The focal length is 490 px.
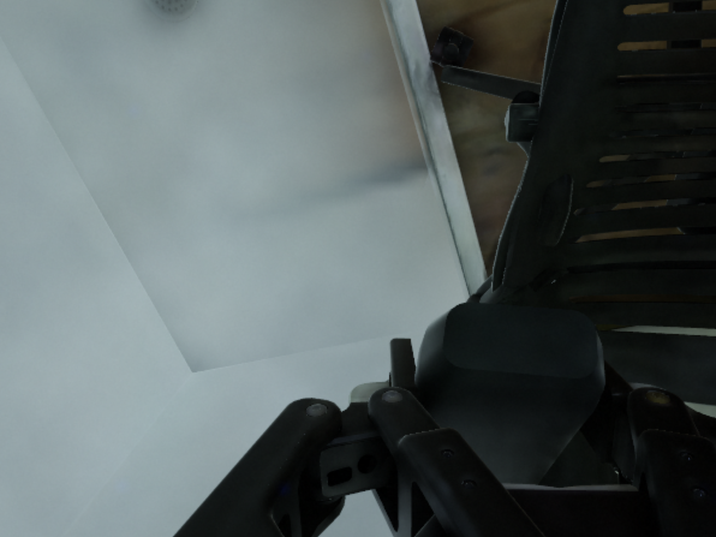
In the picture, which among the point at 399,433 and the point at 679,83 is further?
the point at 679,83

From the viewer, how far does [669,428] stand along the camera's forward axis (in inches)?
4.08

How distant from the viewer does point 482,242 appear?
3.097 ft

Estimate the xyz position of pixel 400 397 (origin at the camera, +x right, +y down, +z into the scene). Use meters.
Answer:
(0.011, 0.032, 0.120)

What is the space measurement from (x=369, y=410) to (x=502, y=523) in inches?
1.95

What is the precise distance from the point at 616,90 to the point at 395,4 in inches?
20.73

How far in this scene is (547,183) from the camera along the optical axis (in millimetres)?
393

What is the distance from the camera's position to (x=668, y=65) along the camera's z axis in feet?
1.216

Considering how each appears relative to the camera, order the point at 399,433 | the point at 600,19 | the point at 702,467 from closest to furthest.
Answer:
the point at 702,467, the point at 399,433, the point at 600,19

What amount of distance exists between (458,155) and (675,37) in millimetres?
527

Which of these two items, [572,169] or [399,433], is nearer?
[399,433]

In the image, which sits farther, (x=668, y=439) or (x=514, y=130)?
(x=514, y=130)

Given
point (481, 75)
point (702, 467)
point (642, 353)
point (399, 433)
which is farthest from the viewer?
point (481, 75)

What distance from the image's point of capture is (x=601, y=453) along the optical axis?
0.132 meters

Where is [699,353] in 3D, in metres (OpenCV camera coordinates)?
(0.335, 0.084, 0.475)

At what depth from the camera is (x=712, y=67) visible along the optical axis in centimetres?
37.5

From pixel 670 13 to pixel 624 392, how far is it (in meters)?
0.346

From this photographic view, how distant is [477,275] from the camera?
3.186 feet

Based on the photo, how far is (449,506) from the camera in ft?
0.259

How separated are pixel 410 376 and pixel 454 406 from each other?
0.015 metres

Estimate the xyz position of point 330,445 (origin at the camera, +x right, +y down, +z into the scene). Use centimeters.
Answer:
(-0.6, 4.1, 11.2)

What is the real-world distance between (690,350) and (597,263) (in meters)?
0.147

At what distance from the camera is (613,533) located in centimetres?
8.0
